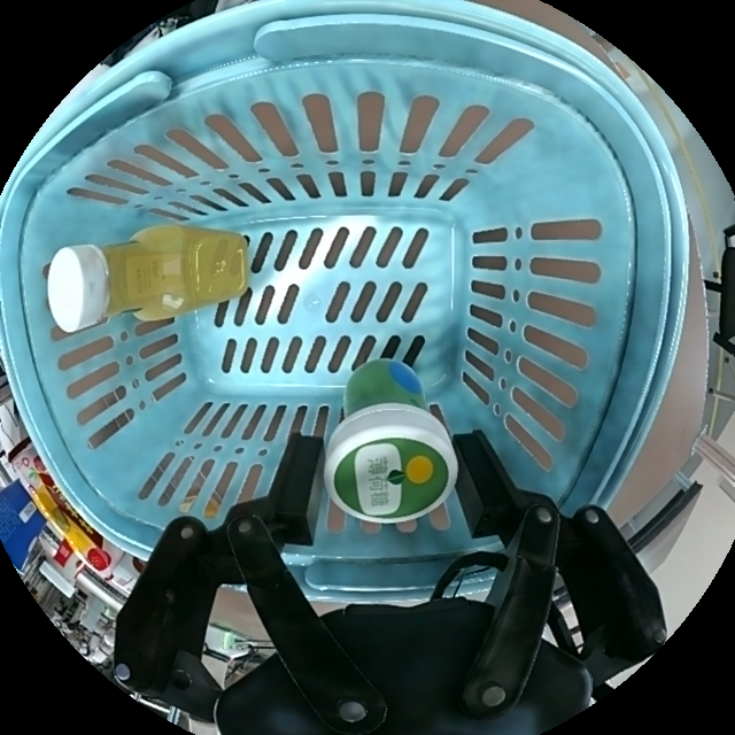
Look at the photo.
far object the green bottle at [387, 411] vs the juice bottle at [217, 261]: The juice bottle.
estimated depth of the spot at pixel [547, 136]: 6.5 centimetres.
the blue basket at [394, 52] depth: 4.2 centimetres.
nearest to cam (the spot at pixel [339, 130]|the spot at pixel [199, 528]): The spot at pixel [199, 528].
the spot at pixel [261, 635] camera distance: 62.2 centimetres.
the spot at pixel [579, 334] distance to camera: 9.9 centimetres.
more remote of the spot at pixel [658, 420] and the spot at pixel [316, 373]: The spot at pixel [658, 420].
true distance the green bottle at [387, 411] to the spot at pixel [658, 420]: 55.1 centimetres.
